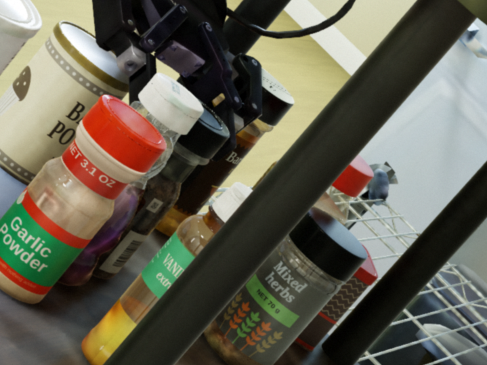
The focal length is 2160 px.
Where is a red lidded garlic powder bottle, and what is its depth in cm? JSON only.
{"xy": [65, 203], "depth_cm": 130.6}
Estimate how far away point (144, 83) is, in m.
1.43
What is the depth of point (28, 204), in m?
1.32
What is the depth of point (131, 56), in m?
1.43
